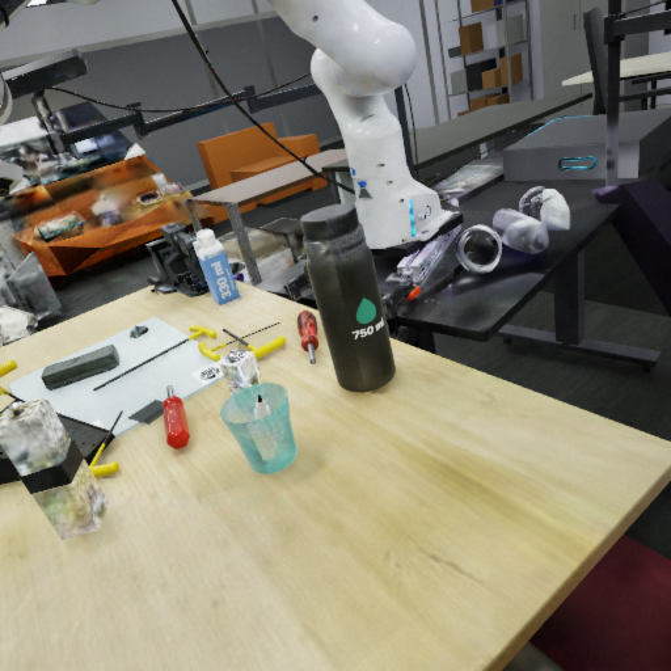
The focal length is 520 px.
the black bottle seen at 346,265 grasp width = 3.1 inches
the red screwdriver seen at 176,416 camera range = 27.1 inches
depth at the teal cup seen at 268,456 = 22.3 inches
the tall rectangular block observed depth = 21.1 inches
